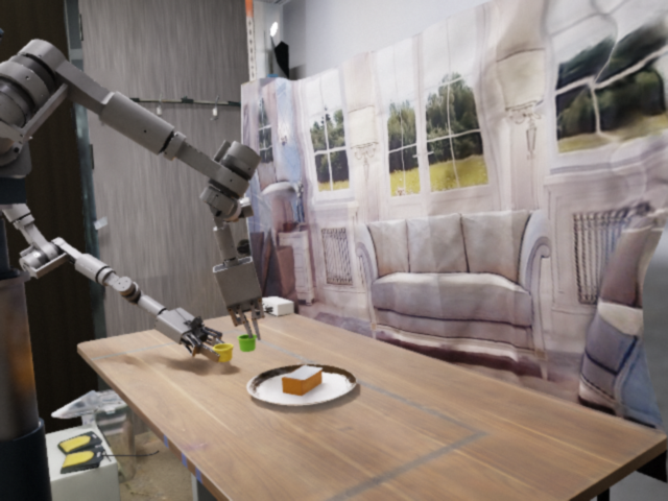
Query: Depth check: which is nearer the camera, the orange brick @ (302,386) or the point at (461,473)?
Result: point at (461,473)
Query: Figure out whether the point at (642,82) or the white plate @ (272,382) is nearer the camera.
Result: point at (642,82)
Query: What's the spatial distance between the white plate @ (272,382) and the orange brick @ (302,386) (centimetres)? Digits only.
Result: 12.5
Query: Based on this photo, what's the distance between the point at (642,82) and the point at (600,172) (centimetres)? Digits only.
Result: 18.1
